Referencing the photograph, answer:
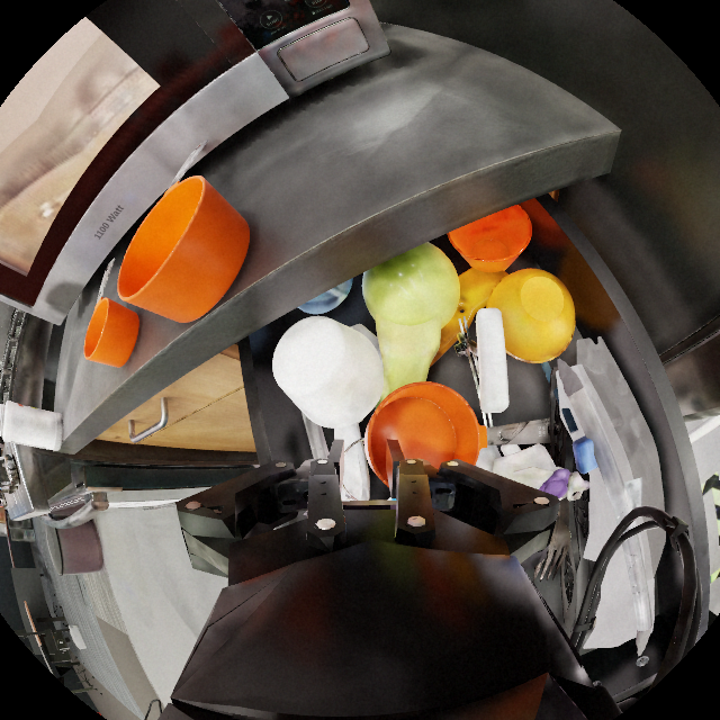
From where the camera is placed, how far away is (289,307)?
189mm

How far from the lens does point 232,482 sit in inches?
4.15

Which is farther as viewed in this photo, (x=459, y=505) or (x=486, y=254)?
(x=486, y=254)

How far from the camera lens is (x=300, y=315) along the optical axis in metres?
0.312

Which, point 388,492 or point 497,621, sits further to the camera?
point 388,492

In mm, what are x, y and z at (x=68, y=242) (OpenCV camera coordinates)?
(-323, -130, 206)

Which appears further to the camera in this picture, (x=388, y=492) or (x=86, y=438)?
(x=86, y=438)

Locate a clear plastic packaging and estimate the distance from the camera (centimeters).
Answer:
[614,486], 13.1 centimeters

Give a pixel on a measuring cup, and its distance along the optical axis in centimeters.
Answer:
[182,245], 12.5 centimeters

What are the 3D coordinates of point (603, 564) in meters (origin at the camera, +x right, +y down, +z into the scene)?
(0.144, 0.121, 0.108)

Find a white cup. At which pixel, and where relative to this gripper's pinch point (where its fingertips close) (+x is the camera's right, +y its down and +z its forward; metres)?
(309, 352), offset (-0.038, -0.063, 0.033)

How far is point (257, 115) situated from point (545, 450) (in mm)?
337

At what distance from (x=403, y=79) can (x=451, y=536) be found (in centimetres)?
30.3

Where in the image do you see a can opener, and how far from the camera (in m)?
(498, 403), 0.177 m

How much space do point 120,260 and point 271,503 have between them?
1.154ft

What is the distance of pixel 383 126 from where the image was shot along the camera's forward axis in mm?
160

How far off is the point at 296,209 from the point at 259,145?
0.127 meters

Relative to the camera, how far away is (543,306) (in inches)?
6.76

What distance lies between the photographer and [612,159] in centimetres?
11.9

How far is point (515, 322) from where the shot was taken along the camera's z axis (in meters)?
0.187

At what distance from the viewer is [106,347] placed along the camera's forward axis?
17.5 centimetres
